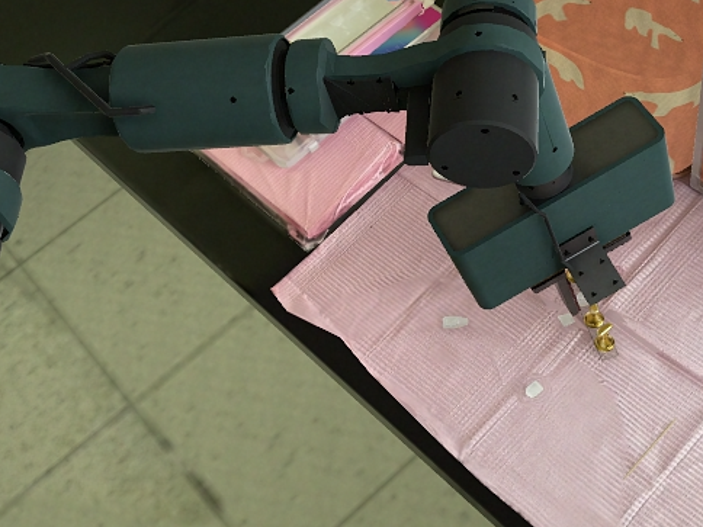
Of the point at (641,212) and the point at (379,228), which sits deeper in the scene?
The point at (379,228)
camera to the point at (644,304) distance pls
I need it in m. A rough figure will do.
0.80 metres
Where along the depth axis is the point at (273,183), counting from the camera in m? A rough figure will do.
0.92 metres
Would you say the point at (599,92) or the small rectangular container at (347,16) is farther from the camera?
The small rectangular container at (347,16)
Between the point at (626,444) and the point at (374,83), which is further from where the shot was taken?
The point at (626,444)
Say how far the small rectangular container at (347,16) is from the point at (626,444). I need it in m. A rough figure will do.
0.44 metres
